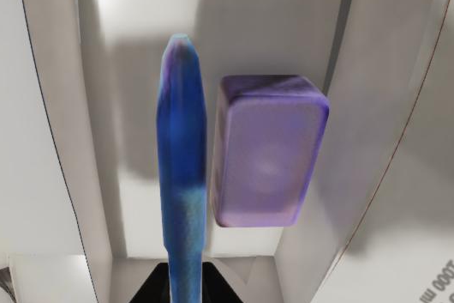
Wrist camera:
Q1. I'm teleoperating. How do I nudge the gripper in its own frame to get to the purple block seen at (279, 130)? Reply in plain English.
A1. The fingertips need to go 0.037 m to the right, 0.036 m up and 0.041 m forward.

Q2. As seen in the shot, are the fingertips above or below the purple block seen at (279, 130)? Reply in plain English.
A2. In the shot, the fingertips are below the purple block seen at (279, 130).

